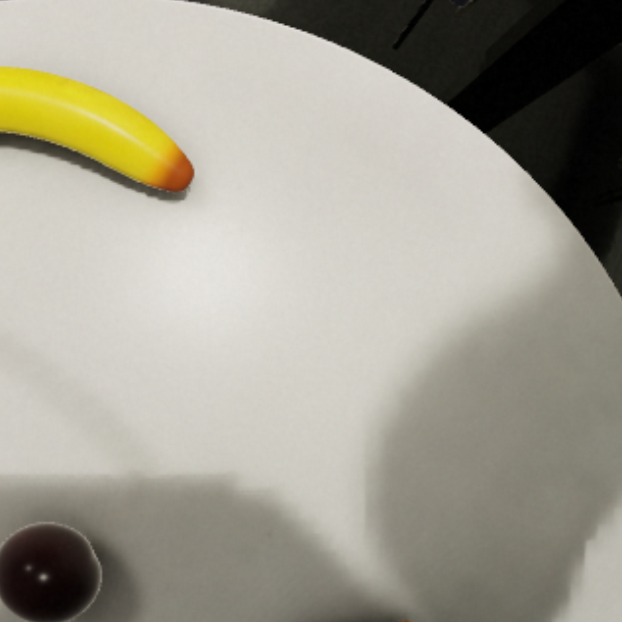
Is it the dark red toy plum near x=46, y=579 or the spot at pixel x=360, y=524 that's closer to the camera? dark red toy plum near x=46, y=579
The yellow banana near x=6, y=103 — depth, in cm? 24.2
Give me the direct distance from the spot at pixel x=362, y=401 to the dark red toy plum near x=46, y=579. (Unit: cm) 18.3
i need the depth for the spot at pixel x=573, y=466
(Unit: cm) 34.0
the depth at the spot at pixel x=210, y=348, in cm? 28.9
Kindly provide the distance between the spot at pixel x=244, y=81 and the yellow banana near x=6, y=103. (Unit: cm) 12.8
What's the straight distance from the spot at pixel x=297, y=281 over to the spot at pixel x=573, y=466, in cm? 21.3
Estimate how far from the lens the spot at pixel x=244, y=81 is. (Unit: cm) 30.4
